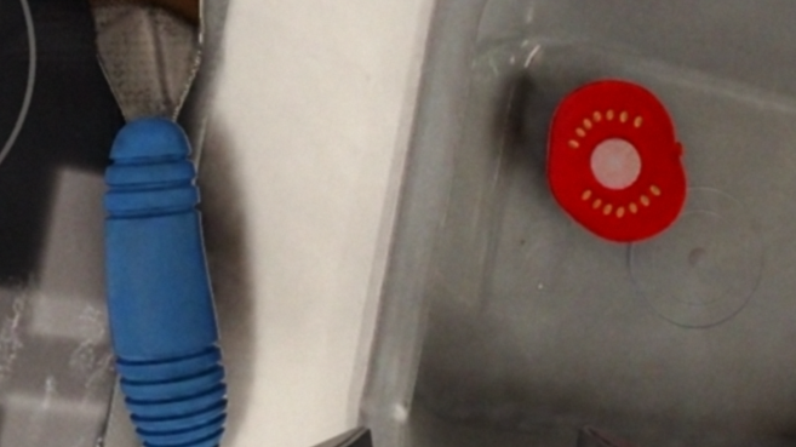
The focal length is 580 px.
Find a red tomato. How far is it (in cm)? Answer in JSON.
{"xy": [588, 159], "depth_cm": 19.9}
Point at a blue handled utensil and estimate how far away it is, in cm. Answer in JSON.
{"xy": [179, 419], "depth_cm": 13.2}
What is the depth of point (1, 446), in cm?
13.6
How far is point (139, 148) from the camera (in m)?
0.129
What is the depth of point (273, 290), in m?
0.148
